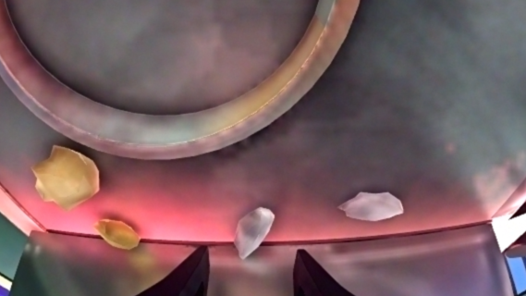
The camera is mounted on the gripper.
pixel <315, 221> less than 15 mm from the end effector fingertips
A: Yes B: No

B

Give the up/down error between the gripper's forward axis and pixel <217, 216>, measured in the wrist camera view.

up: 13 mm

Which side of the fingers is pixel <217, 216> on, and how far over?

left: 15 mm

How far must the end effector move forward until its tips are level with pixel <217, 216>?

11 mm

